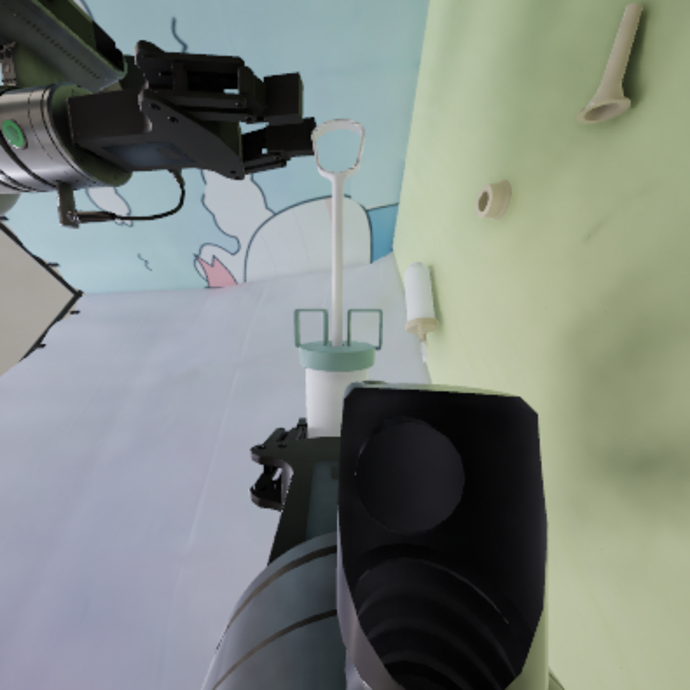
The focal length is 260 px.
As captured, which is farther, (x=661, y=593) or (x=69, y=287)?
(x=69, y=287)

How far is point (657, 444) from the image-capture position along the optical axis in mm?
153

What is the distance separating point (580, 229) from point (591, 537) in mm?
211

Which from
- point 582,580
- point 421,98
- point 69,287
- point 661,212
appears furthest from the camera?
point 69,287

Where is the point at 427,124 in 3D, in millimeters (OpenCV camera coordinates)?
(128, -366, 454)

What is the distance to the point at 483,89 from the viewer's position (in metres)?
0.294

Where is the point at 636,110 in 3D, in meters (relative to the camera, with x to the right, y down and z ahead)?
(0.155, -0.126, 0.157)

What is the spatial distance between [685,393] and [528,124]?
227mm

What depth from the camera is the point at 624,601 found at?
0.566ft

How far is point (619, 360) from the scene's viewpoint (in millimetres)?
170

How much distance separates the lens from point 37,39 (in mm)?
163

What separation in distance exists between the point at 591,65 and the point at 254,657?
0.307 m

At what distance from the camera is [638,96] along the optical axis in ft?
0.512

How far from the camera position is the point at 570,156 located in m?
0.197

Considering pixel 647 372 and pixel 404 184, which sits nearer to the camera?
pixel 647 372

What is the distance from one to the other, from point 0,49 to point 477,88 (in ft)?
1.352

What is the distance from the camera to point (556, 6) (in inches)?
8.00
